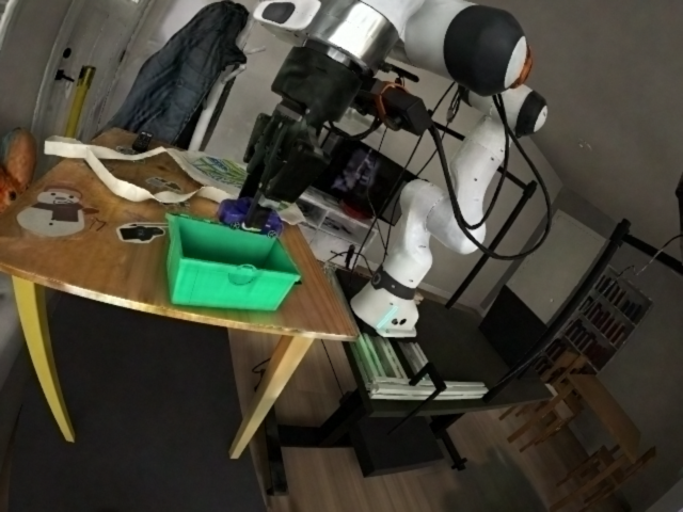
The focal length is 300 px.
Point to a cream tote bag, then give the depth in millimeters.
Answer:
(232, 181), 613 millimeters

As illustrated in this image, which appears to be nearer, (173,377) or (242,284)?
(242,284)

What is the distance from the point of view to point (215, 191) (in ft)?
1.681

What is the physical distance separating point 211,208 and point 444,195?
51.7 centimetres

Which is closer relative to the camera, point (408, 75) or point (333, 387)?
point (408, 75)

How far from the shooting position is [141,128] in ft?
2.393

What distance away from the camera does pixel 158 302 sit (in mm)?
257

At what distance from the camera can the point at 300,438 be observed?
1.098 meters

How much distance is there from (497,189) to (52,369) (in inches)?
26.50

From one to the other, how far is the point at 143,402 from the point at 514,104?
1097mm

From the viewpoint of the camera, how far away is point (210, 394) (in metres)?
0.721

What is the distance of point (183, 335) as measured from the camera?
836 mm

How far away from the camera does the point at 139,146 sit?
0.505 metres

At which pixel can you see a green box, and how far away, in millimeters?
(204, 265), 255 millimeters

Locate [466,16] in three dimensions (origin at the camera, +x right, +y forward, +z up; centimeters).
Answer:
(11.4, 19.3, 21.8)

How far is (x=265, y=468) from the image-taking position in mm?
962

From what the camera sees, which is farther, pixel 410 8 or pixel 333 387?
pixel 333 387

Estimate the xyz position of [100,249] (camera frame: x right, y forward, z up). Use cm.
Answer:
(-26.9, 25.8, 0.8)

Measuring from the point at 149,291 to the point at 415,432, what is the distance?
58.13 inches
